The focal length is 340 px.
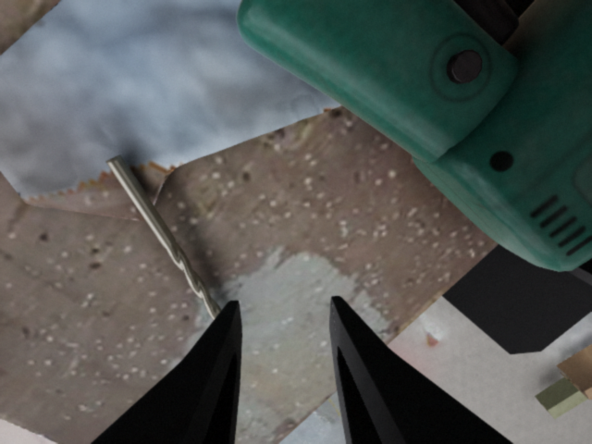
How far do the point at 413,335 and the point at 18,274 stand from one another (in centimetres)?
123.2

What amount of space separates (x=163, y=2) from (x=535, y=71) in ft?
0.412

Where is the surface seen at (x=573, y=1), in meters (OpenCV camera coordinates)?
(0.081, -0.064, 0.098)

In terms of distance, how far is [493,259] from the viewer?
83.5 centimetres

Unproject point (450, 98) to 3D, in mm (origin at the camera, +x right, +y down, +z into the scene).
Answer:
(46, -37, 101)

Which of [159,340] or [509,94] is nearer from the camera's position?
[509,94]

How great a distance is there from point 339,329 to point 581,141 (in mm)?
86

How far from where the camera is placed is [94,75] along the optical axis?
0.421 feet

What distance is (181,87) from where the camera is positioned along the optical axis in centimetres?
13.1

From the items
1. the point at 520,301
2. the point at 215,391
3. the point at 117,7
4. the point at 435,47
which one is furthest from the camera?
the point at 520,301

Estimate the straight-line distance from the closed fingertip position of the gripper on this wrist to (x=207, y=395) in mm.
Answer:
47

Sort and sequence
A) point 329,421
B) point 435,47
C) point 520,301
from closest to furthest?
point 435,47, point 520,301, point 329,421

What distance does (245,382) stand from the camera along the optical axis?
0.618ft

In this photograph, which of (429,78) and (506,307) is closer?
(429,78)

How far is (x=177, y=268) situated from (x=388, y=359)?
12.0cm

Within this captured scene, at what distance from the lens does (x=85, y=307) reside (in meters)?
0.167

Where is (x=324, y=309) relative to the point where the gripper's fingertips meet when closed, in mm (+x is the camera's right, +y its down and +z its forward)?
(18, 16, 66)

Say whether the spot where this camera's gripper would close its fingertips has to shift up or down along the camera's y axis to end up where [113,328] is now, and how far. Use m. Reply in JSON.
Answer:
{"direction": "down", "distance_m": 0.025}

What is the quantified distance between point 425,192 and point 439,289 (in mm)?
54

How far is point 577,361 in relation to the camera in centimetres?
119.0

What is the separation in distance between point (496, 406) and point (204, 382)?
165.9cm

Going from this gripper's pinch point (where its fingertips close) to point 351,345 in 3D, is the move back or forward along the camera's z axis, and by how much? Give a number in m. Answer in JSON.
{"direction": "back", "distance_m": 0.030}

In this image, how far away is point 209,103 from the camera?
0.134 m

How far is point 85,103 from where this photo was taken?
131 mm

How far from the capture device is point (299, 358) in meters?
0.185

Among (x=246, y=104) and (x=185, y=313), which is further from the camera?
(x=185, y=313)

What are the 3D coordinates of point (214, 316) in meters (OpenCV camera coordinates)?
(-0.040, 0.046, 0.165)
